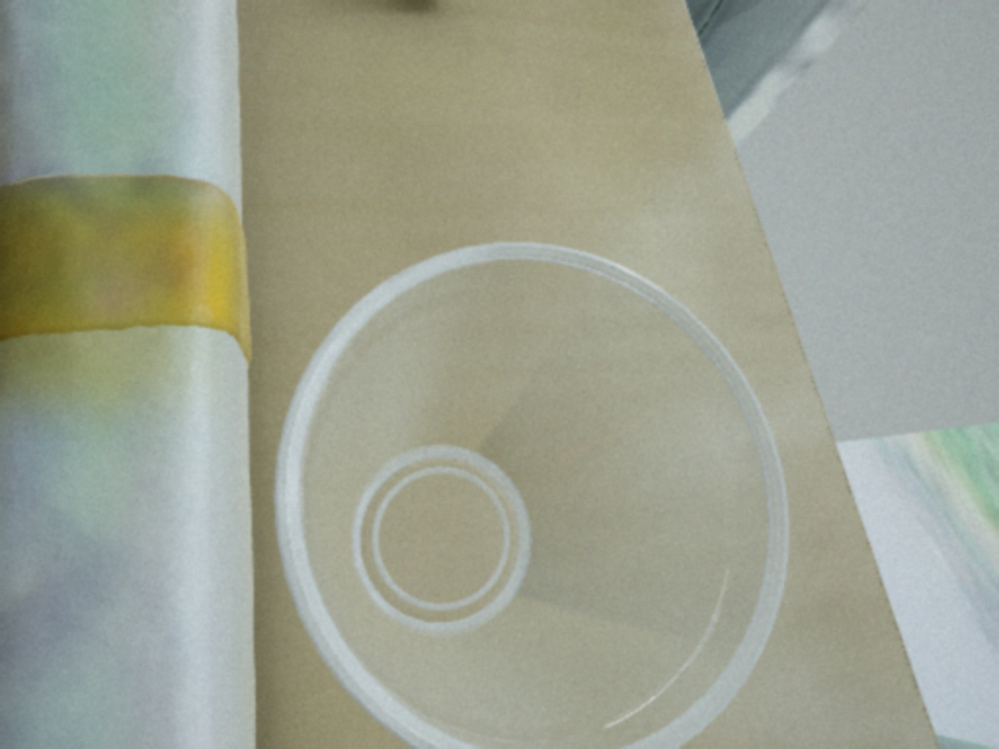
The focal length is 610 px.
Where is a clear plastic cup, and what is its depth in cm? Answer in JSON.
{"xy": [516, 418], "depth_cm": 18.7}
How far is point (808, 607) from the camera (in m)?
0.241
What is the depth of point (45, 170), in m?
0.148
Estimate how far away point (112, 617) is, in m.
0.127
